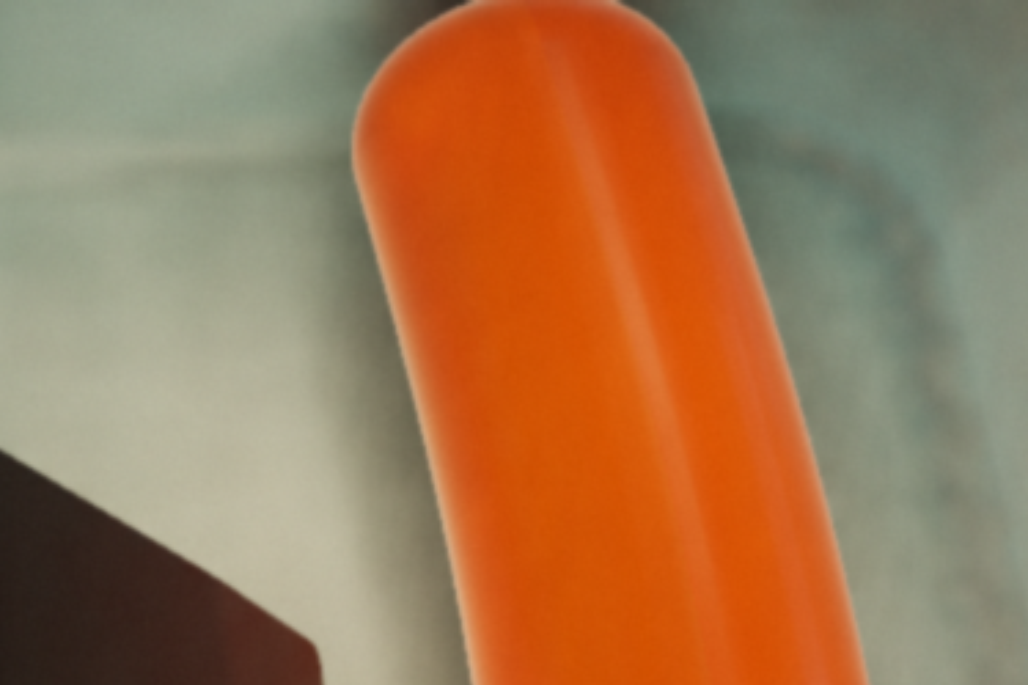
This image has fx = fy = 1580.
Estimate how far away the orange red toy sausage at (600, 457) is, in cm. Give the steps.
Actual size ≈ 2.6 cm
Opposite edges: (434, 491), (802, 417)
Apparent size = sqrt((802 - 434)^2 + (491 - 417)^2) = 375 px
Depth = focal length * actual size / apparent size = 1580 * 2.6 / 375 = 11.0 cm
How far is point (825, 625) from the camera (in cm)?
10.2
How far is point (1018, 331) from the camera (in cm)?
12.4
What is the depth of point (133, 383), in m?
0.123
